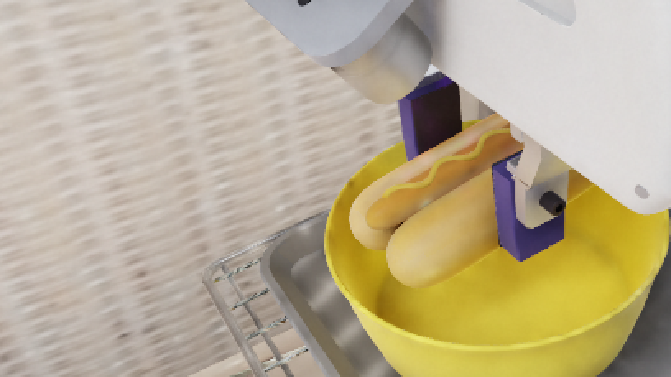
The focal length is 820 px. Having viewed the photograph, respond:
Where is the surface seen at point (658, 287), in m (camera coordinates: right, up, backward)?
(0.124, -0.038, -0.305)

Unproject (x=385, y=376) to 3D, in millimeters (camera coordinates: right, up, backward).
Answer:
(18, -68, -299)

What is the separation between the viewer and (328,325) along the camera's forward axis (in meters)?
0.324

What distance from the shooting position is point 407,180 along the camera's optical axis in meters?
0.277

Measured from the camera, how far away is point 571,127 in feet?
0.598

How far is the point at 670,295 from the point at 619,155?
0.155m

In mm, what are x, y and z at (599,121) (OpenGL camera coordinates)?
(57, 14, -171)

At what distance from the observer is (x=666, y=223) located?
26.6cm

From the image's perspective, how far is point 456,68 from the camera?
222 mm

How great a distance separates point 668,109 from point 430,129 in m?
0.143

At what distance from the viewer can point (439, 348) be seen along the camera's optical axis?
0.809 ft

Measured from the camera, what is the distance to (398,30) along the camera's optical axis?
0.711ft

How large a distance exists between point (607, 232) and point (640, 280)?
34 mm

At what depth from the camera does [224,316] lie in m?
0.339

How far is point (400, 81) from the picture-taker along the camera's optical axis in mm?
223

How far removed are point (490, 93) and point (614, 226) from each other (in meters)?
0.128
